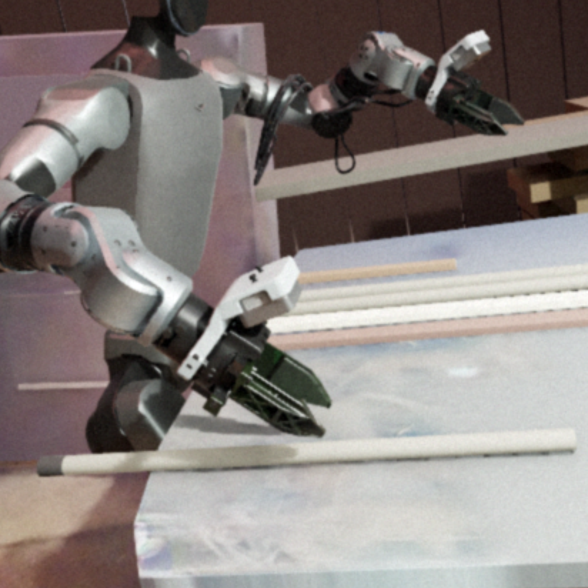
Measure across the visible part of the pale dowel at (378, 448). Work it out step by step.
Real span ≈ 43.0 cm
Endpoints: (37, 466), (575, 439)
Span in pixels = √((575 − 37)² + (466 − 439)²) = 539 px
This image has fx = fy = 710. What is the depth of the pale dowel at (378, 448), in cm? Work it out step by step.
Depth = focal length × real span / span in pixels = 710 × 43.0 / 539 = 56.6 cm
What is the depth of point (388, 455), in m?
0.536
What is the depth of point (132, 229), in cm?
55.9
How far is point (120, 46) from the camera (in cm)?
87.4
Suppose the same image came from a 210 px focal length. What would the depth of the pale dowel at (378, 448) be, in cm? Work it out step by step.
Depth = focal length × real span / span in pixels = 210 × 43.0 / 539 = 16.8 cm
